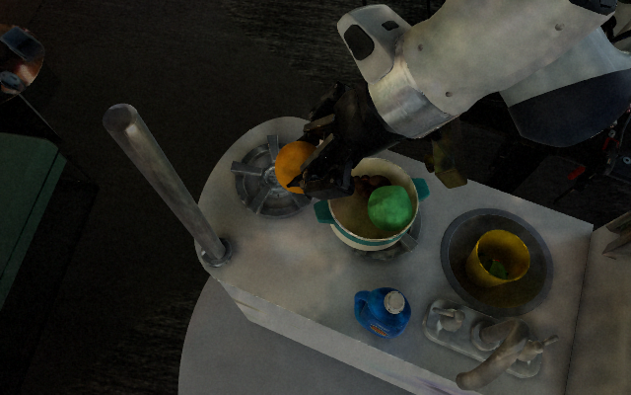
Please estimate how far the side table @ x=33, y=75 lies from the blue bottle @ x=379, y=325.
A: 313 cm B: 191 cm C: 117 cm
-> B
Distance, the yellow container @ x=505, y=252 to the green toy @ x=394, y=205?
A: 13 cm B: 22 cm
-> B
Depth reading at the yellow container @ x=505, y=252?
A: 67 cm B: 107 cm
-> A
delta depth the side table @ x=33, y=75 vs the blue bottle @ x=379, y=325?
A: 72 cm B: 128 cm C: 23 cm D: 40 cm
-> B
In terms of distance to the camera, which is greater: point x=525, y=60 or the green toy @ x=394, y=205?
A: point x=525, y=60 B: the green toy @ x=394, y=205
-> B
